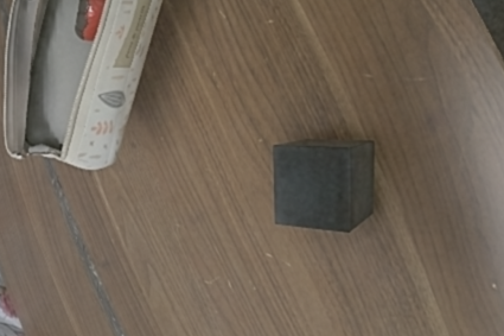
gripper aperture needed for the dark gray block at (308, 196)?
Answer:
7.0 centimetres
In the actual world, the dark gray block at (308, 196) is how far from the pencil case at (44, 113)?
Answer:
20.9 centimetres
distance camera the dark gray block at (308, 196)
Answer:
27.9 centimetres
